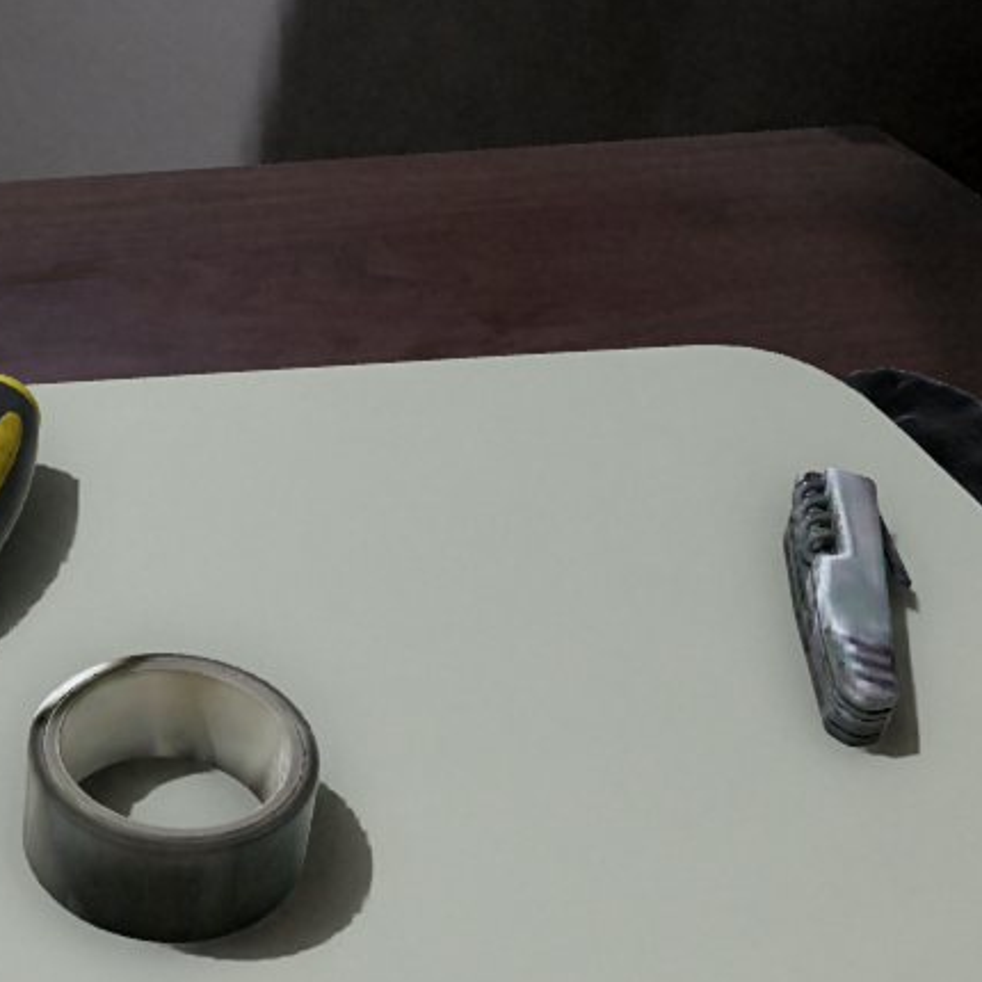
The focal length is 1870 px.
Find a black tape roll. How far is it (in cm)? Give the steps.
Position in the image: (85, 727)
Endpoints: (25, 787), (312, 809)
Span in the image = sqrt((312 - 25)^2 + (809 - 787)^2) = 288 px
True span: about 3.8 cm
Depth = focal length * true span / span in the image = 1870 * 3.8 / 288 = 24.7 cm
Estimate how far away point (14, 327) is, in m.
0.448
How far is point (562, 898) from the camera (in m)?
0.263
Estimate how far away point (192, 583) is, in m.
0.312
